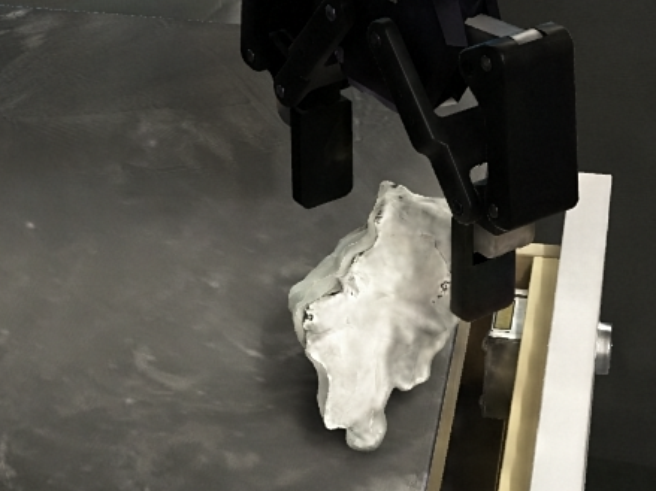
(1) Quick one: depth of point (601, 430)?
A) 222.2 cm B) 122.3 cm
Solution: A) 222.2 cm
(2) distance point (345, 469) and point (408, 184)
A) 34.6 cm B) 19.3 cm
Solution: B) 19.3 cm
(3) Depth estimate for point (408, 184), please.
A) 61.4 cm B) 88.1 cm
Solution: B) 88.1 cm
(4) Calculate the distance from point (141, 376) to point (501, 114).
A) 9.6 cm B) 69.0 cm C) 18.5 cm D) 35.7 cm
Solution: C) 18.5 cm
